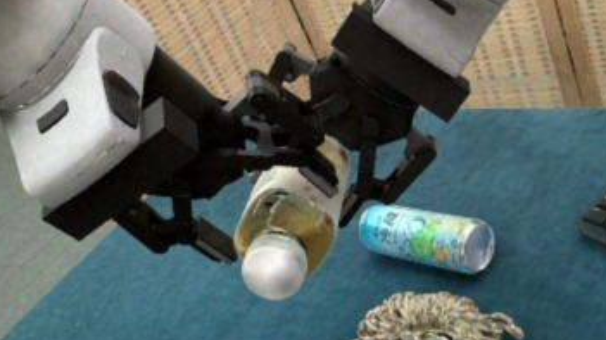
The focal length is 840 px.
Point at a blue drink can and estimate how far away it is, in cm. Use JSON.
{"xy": [460, 242], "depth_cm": 84.2}
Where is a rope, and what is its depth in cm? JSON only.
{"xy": [453, 323], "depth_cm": 78.4}
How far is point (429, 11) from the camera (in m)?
0.511
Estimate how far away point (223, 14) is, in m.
1.419
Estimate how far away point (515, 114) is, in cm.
108.0
